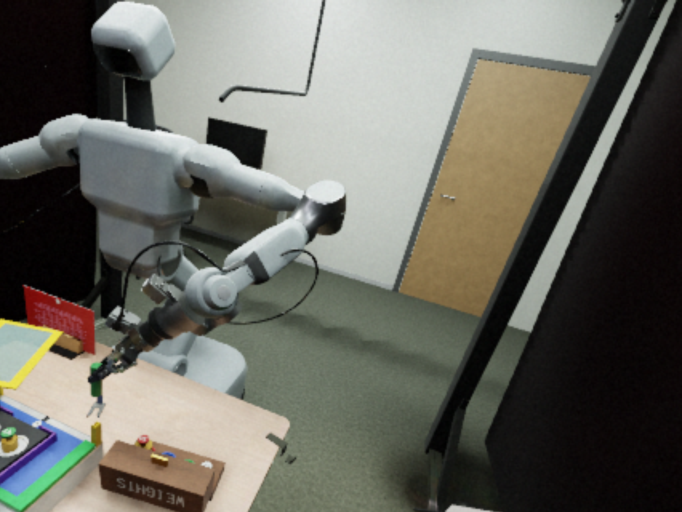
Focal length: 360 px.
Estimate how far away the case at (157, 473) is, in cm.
64.3
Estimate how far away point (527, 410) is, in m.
1.330
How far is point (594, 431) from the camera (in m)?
0.930
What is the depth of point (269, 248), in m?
0.706
